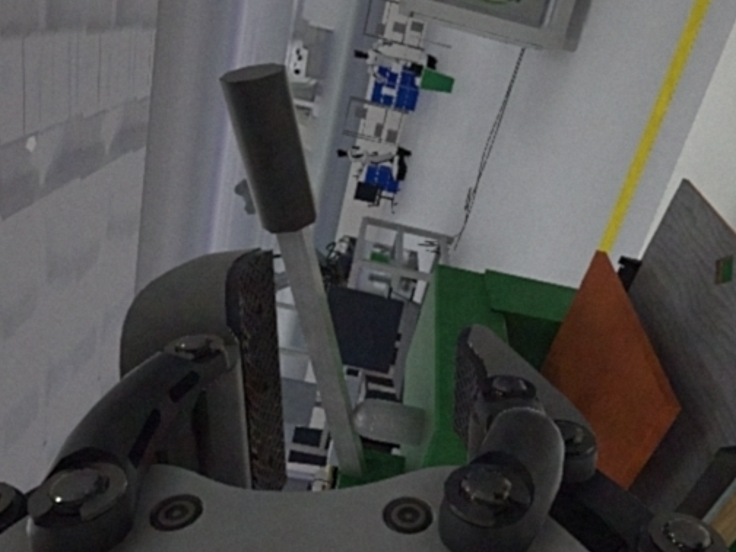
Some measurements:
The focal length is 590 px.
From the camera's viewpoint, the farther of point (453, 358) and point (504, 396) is point (453, 358).
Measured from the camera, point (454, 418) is 5.1 inches away.
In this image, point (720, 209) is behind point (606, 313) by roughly 4.1 inches.
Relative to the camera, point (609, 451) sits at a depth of 10.2 inches.
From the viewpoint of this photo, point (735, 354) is 9.1 inches away.
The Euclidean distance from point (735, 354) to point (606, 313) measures 2.6 inches.
